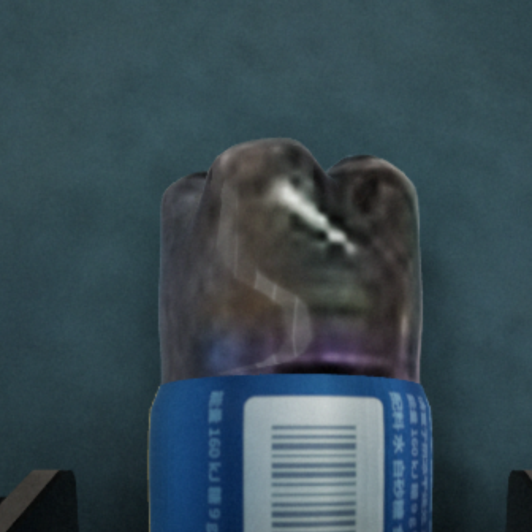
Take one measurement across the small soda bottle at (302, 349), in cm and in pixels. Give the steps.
Physical span ≈ 5.1 cm
Endpoints: (160, 349), (420, 349)
Span in the image = 420 - 160 = 260 px
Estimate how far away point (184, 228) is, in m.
0.124
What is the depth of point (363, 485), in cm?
10.3
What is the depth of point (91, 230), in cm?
17.5
